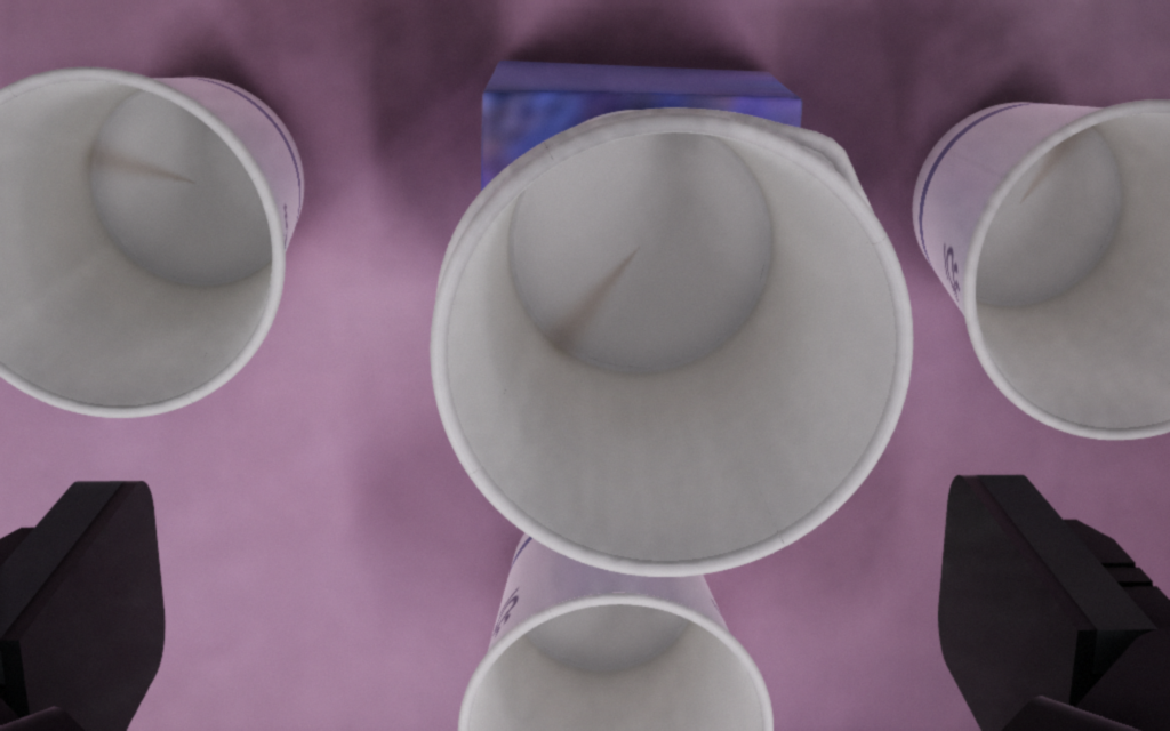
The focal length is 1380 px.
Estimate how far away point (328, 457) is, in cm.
39.1
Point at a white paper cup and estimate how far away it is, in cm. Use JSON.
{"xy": [185, 219], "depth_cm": 36.2}
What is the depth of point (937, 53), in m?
0.361
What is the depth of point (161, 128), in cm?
35.4
